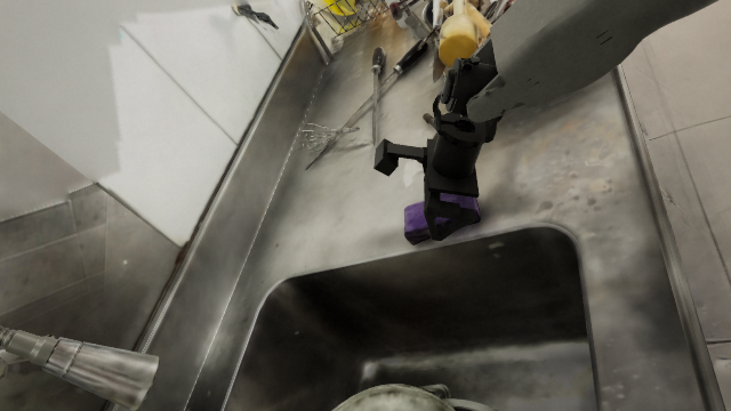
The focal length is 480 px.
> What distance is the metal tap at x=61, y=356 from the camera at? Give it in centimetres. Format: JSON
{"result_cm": 37.6}
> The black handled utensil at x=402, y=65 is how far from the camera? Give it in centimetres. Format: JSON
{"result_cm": 110.0}
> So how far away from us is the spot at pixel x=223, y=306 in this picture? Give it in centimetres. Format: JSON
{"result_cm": 88.6}
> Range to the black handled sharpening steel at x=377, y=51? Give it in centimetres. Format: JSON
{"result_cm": 120.2}
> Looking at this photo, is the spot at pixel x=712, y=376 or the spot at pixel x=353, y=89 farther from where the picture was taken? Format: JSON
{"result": "spot at pixel x=353, y=89"}
